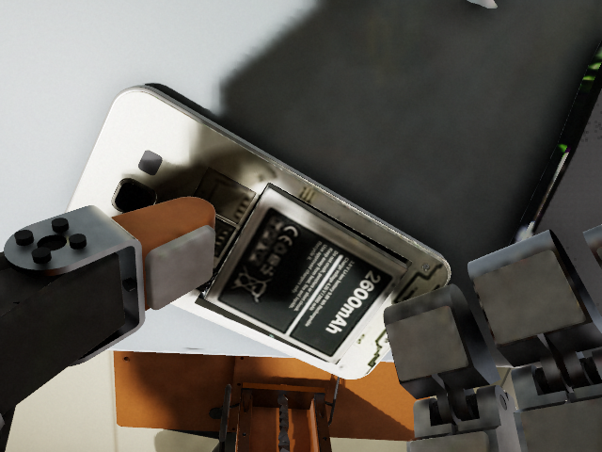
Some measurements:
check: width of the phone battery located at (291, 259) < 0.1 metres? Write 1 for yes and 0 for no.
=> 1
